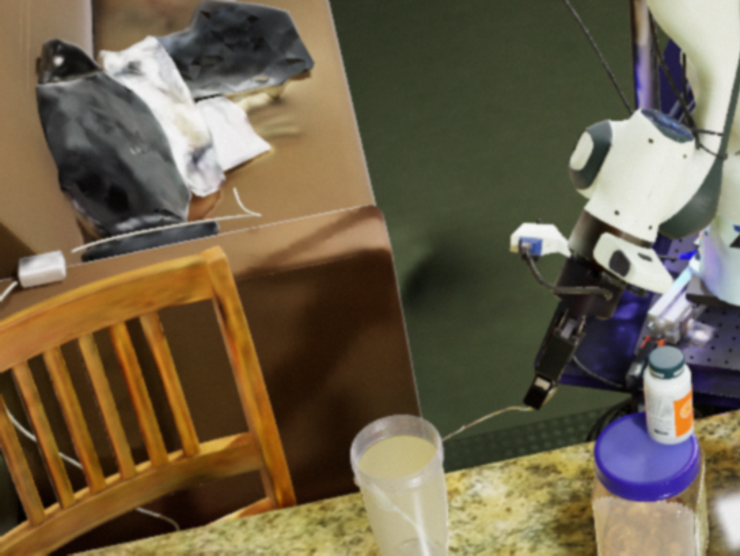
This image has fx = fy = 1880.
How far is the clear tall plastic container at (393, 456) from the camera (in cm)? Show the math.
Actual size ~ 9.3 cm
Opposite edges: (359, 489), (445, 483)
Size in the image = sqrt((445 - 359)**2 + (489 - 483)**2) = 86 px
Depth = focal length * actual size / size in the image = 1880 * 9.3 / 86 = 203.3 cm
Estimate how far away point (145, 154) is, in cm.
349.9
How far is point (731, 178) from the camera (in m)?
2.570
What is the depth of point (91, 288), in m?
2.487
